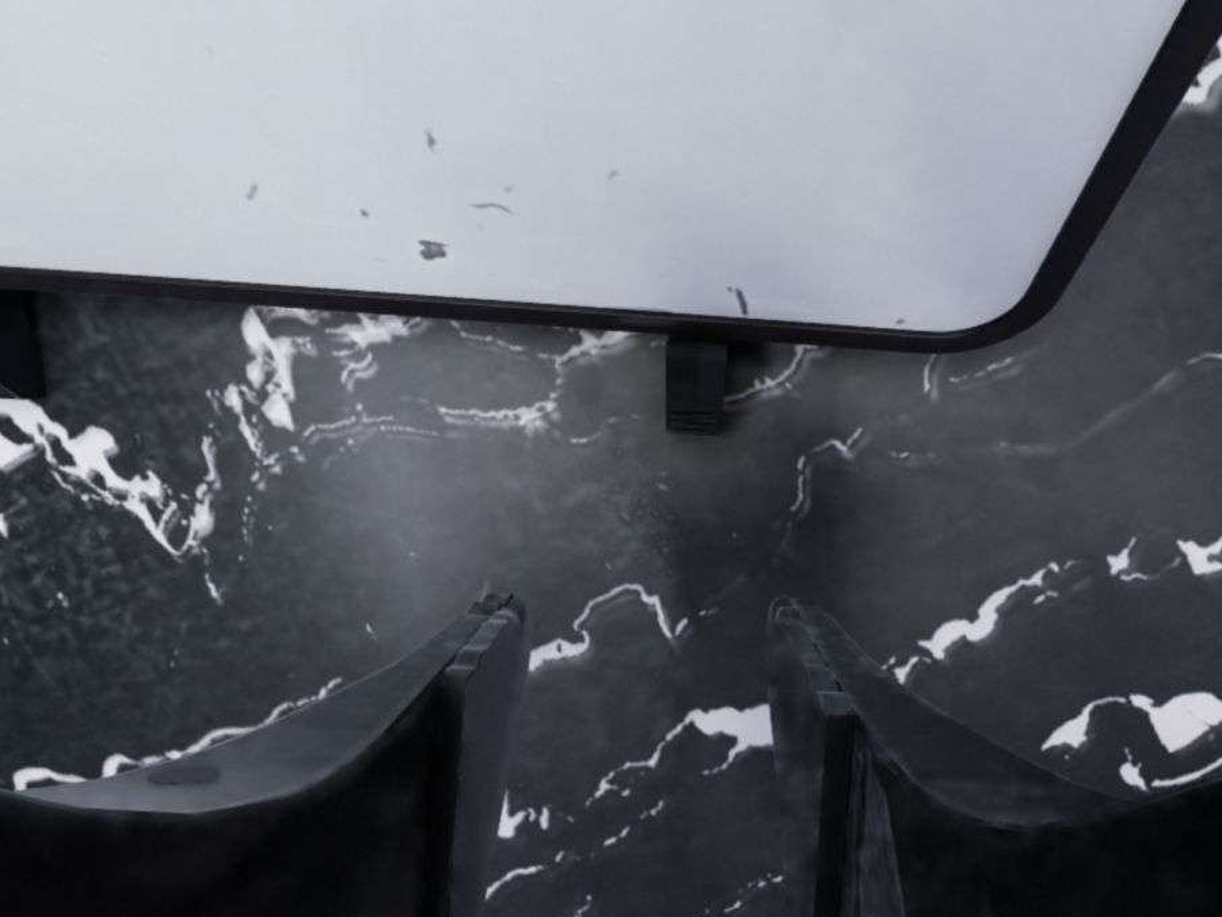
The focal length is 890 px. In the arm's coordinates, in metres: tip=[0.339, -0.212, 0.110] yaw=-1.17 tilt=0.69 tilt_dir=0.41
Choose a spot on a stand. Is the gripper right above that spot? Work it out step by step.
Stand: at (4, 358)
Where the gripper would land: (673, 499)
Offset right in the picture: about -0.149 m
Offset up in the picture: about 0.027 m
Picture right, in the arm's axes = (cos(yaw), sin(yaw)) = (cos(-1.17), sin(-1.17)) = (0.390, -0.921)
Picture up, in the arm's axes = (-sin(yaw), cos(yaw)) = (0.921, 0.390)
Move = offset right * picture right + offset up * picture up = -0.149 * (0.390, -0.921) + 0.027 * (0.921, 0.390) = (-0.033, 0.148) m
Goal = tip + move = (0.339, -0.212) + (-0.033, 0.148) = (0.306, -0.064) m
Length of the move = sqrt((-0.033)^2 + 0.148^2) = 0.152 m
Lined up (within 0.02 m)? 0.152 >= 0.02, so no
